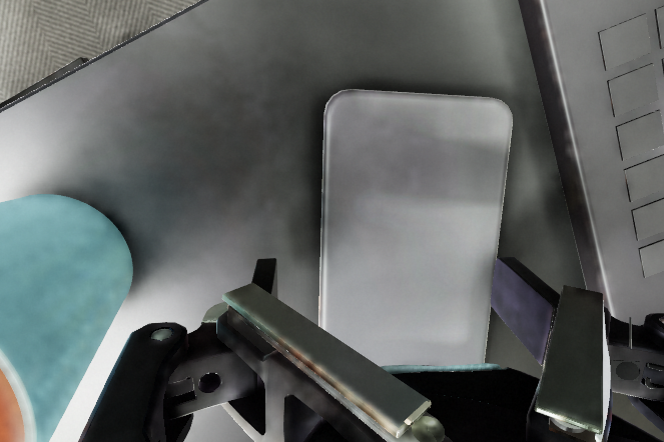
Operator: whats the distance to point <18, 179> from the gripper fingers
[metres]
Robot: 0.14 metres
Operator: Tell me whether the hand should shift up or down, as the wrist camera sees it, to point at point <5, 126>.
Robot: up
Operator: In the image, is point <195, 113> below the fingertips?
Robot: no
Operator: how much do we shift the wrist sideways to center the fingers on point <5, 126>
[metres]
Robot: left: 0.14 metres
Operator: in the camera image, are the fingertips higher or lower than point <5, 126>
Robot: lower
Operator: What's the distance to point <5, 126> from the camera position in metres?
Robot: 0.15 metres
